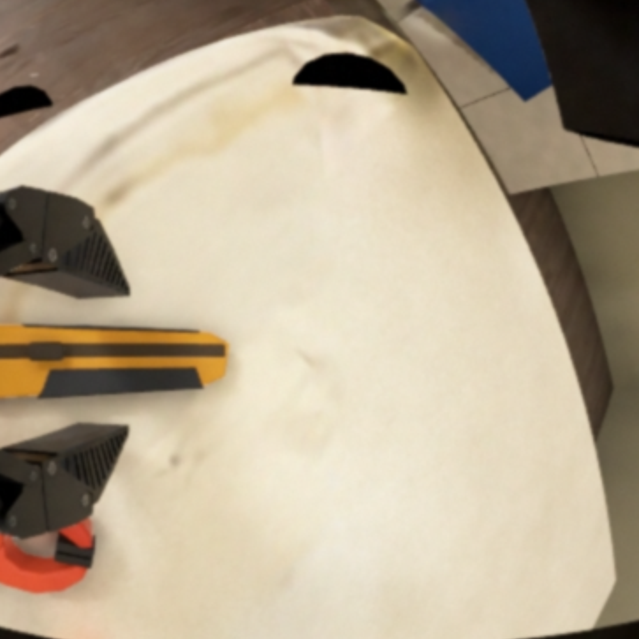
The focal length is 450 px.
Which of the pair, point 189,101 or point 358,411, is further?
point 358,411

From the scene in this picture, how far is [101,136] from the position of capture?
8.42 inches

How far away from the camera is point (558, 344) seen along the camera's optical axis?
1.627 feet

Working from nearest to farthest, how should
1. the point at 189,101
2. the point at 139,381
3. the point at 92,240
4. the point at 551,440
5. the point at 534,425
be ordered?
1. the point at 92,240
2. the point at 139,381
3. the point at 189,101
4. the point at 534,425
5. the point at 551,440

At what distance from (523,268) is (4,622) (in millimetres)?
534

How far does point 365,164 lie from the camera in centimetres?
32.2

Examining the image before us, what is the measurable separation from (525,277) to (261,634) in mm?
421

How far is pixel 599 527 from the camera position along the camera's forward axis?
63.3cm

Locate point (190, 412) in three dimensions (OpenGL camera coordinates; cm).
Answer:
(-7.1, -5.1, -23.5)

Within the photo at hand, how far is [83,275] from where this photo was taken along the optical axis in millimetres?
145

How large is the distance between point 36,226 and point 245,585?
0.243 metres

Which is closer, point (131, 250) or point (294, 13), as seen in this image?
point (131, 250)

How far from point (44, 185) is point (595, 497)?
809 millimetres

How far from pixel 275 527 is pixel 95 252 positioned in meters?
0.199

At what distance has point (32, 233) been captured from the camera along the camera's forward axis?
111mm

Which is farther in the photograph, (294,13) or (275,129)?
(294,13)

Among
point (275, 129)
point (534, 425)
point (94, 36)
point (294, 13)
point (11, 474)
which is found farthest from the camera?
point (94, 36)

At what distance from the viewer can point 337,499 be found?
0.951ft

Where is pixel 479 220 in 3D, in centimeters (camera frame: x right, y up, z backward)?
(15.2, 9.7, -40.3)

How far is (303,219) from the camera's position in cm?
28.6

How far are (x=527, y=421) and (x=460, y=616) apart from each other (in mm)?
222

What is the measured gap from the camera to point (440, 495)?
35.5 cm

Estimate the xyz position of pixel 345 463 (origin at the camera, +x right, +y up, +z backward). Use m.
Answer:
(0.019, -0.098, -0.296)
